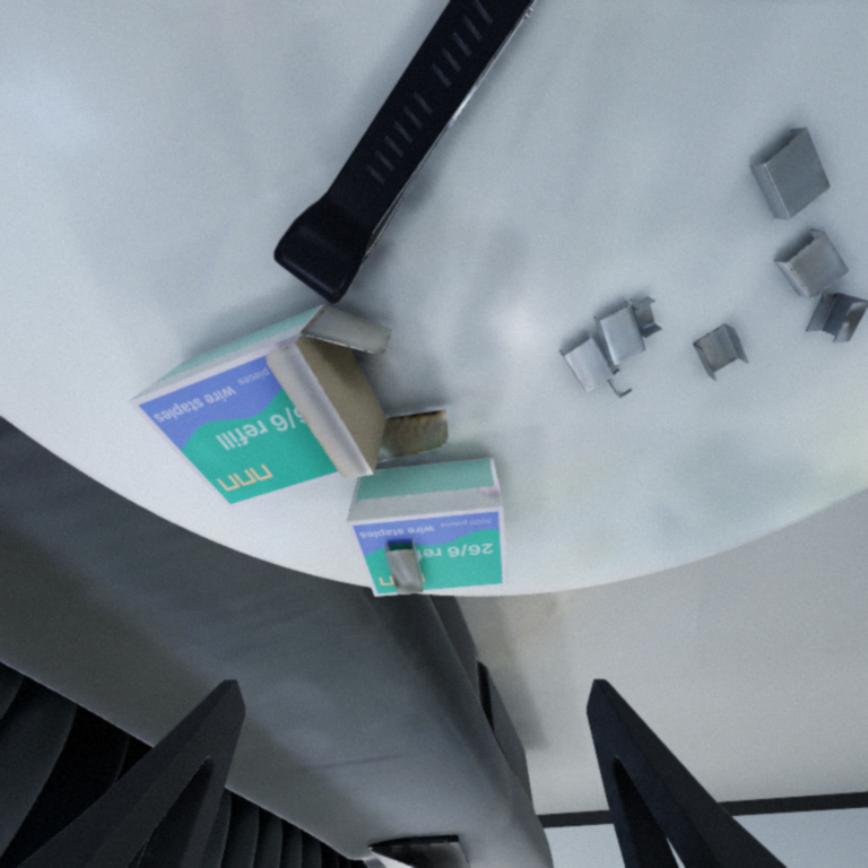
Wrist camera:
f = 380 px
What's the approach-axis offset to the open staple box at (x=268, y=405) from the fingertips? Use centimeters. around 5.5 centimetres
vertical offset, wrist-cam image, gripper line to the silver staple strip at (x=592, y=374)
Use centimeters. up: 6.6 centimetres
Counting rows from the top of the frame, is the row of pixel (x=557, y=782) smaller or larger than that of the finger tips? larger
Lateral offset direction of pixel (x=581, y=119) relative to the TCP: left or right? right
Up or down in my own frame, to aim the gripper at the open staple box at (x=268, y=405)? up
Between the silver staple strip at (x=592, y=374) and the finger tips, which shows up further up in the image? the silver staple strip at (x=592, y=374)
